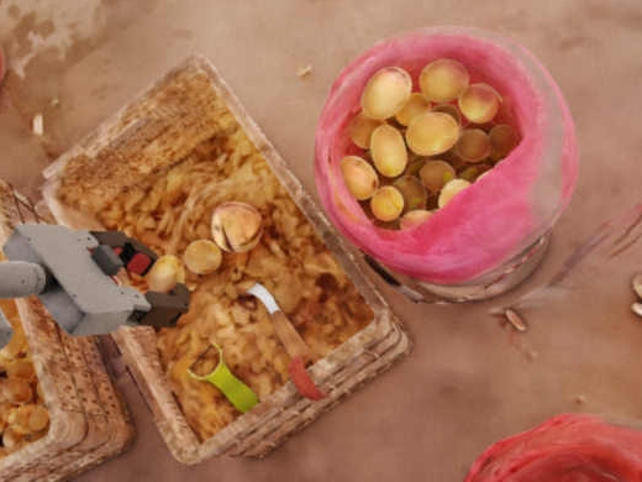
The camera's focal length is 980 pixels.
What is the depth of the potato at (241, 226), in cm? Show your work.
True span ≈ 8.2 cm
Opposite edges: (211, 226), (262, 226)
Span in pixels = 262 - 211 = 51 px
Distance = focal length · true span / span in pixels = 980 · 8.2 / 51 = 157.6 cm
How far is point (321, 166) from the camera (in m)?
1.30
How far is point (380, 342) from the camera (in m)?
1.39
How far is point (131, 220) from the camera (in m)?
1.72
